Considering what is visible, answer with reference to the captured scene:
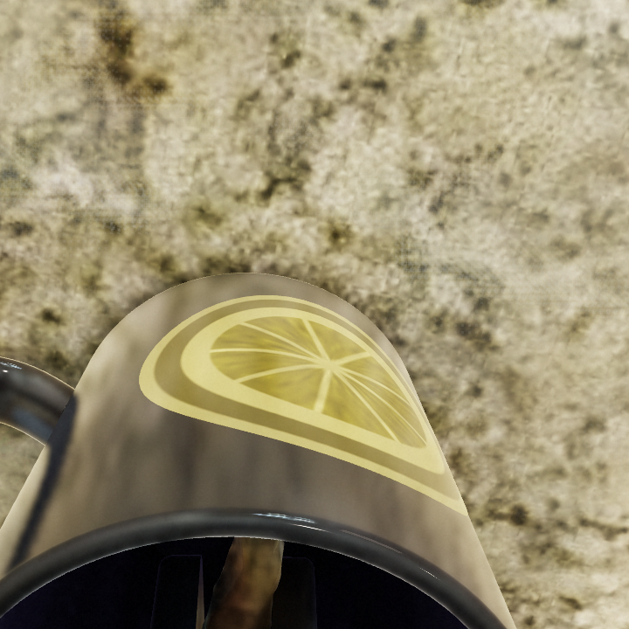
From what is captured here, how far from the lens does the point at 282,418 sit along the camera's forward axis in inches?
4.54

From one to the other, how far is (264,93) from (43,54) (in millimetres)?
47

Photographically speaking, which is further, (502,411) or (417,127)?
(502,411)

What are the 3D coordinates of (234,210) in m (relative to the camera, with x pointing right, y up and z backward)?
(-0.018, 0.023, -0.179)

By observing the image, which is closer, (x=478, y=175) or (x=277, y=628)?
(x=277, y=628)

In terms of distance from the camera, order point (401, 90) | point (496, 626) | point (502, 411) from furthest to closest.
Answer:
point (502, 411) > point (401, 90) > point (496, 626)

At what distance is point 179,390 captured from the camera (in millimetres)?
124

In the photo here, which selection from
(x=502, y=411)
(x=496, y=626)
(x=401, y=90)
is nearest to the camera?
(x=496, y=626)

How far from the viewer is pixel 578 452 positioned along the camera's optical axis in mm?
205

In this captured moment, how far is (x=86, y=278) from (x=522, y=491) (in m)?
0.119

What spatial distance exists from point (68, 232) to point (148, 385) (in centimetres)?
6.5

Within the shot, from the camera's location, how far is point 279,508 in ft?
0.308

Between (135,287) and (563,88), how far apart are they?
0.104 m

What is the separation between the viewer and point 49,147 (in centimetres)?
17.2

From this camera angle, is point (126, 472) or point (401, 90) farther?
point (401, 90)

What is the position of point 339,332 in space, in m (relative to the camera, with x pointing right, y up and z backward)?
(0.005, -0.003, -0.159)

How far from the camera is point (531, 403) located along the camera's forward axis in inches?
7.85

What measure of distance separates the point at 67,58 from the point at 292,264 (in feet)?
0.216

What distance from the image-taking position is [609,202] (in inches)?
7.23

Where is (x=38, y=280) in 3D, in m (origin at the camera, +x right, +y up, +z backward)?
(-0.063, 0.008, -0.182)

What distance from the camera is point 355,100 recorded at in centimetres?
17.3

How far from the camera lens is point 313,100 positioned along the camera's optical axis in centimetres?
17.2

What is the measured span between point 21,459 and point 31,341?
0.104ft
